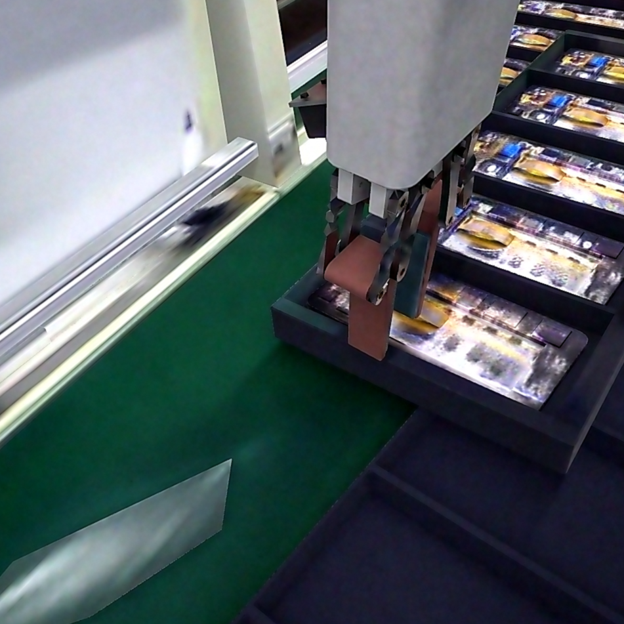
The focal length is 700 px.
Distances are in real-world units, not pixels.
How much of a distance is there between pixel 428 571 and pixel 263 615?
8.4 centimetres

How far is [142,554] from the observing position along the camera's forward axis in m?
0.366

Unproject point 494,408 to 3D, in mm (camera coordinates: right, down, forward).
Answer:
(93, 49, 356)

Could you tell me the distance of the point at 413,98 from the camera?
9.19 inches

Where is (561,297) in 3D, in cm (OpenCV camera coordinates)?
(14.9, -0.9, 41.5)

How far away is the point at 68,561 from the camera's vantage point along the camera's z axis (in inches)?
14.36

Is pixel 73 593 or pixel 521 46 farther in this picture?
pixel 521 46

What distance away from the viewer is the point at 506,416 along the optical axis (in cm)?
35.3

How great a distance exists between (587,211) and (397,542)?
26.8 cm

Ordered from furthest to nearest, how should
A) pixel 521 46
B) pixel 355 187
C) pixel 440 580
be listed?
pixel 521 46 > pixel 440 580 > pixel 355 187

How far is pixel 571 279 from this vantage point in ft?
1.457

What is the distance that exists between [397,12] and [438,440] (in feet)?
0.820

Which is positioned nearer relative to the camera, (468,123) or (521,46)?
(468,123)

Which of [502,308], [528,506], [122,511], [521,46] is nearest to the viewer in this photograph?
[528,506]

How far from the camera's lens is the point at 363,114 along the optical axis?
0.247 metres

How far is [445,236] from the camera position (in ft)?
1.584

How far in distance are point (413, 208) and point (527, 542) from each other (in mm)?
181

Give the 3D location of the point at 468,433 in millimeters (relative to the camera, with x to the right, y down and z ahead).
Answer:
(89, 69, 398)

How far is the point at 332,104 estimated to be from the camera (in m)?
0.253

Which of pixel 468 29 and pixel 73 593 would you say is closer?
pixel 468 29

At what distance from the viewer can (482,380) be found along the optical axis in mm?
387

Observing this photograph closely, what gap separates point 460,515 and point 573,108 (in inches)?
15.61

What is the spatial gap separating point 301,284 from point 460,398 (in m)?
0.129
